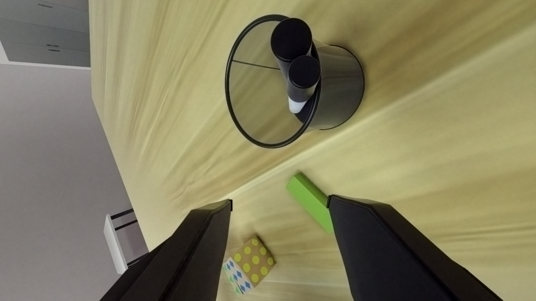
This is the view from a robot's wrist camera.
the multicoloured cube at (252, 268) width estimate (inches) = 3.0
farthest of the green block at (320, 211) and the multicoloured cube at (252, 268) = multicoloured cube
